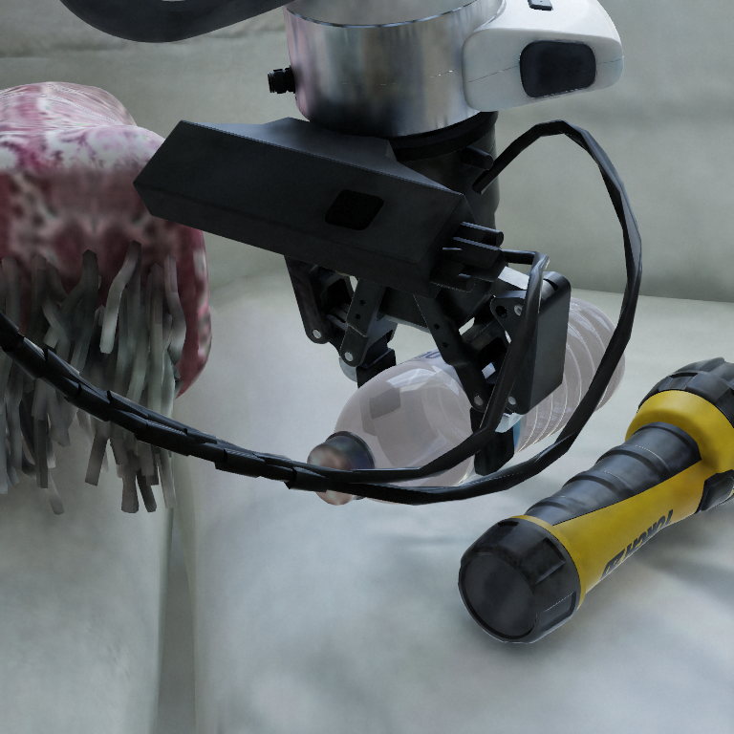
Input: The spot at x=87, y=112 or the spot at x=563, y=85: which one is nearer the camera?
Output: spot at x=563, y=85
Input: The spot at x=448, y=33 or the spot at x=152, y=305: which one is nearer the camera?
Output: spot at x=448, y=33
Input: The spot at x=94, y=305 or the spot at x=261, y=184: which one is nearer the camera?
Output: spot at x=261, y=184
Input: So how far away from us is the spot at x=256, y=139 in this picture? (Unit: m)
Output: 0.710
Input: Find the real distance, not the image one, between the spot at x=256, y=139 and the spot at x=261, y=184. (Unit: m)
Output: 0.028
